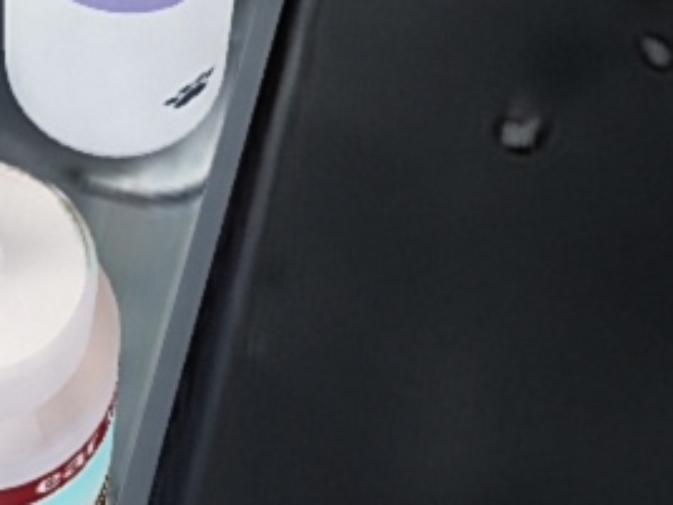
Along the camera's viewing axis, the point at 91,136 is sixty-six centimetres out.
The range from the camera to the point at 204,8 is sixty-two centimetres.
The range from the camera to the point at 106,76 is sixty-three centimetres.
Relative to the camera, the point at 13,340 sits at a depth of fifty centimetres.
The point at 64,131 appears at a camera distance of sixty-six centimetres.
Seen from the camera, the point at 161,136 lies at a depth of sixty-six centimetres.
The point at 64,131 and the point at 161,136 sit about two centimetres from each other.
